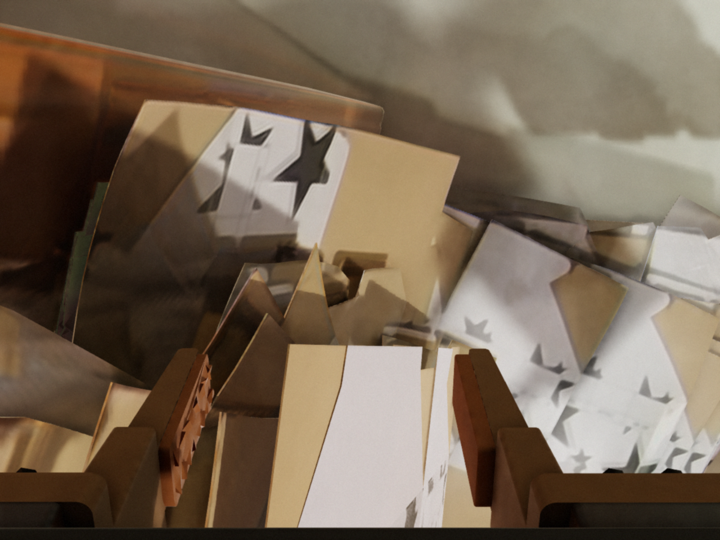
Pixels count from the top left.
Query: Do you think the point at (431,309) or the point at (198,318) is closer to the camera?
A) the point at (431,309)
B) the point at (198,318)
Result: B
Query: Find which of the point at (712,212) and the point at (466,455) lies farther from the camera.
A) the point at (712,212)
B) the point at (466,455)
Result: A
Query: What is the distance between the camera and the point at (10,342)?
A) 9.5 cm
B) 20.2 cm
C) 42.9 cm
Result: B
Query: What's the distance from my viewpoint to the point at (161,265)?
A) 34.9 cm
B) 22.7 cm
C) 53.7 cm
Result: A
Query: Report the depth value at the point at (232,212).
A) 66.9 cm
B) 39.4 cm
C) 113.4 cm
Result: B
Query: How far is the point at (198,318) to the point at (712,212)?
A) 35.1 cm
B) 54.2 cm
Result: B
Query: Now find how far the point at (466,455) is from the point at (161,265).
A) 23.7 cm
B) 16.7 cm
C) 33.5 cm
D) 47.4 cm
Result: A
